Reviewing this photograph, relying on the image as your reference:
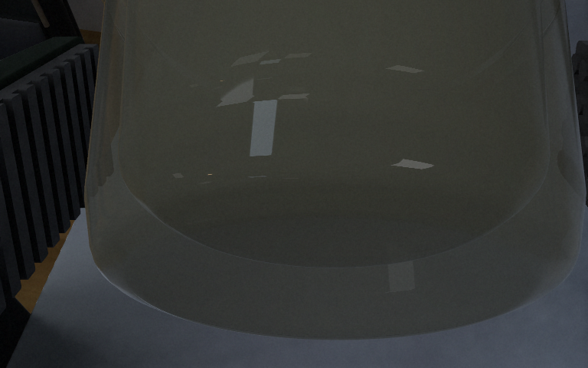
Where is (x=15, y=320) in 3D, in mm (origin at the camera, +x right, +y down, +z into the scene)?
(-98, 48, 244)

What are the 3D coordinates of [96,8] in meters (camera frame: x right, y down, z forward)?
(-0.482, -0.428, 1.697)

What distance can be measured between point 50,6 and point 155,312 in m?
1.28

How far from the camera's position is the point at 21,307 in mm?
247

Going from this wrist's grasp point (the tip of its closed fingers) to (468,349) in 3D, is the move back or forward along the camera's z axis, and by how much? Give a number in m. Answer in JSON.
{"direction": "forward", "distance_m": 0.118}

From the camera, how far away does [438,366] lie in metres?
0.23

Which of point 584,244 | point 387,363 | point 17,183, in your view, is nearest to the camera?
point 17,183

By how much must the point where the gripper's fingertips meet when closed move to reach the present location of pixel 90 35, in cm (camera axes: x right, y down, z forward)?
(-52.2, -36.1, 164.1)

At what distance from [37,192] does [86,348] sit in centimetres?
17.0

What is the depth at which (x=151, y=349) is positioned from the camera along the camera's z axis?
24.3 cm

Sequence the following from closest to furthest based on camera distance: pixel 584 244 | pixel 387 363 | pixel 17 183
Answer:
1. pixel 17 183
2. pixel 387 363
3. pixel 584 244

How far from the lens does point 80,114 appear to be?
10.3 cm

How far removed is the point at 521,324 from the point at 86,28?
67.04 inches

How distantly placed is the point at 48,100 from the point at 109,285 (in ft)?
0.58

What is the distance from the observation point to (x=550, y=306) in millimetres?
245

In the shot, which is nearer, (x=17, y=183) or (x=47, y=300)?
(x=17, y=183)

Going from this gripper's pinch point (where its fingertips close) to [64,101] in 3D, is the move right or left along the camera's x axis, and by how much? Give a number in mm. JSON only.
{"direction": "left", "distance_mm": 39}

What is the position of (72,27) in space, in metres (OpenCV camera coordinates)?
(-0.467, -0.330, 1.463)

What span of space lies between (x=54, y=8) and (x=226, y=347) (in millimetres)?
1304

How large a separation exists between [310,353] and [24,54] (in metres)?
0.17

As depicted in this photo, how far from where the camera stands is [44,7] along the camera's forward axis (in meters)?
1.38

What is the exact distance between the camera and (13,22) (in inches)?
56.08

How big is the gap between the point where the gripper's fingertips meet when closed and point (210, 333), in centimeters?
14.7

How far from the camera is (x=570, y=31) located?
31.7 centimetres

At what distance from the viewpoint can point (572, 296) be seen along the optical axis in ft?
0.81

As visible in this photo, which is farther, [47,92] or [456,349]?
[456,349]
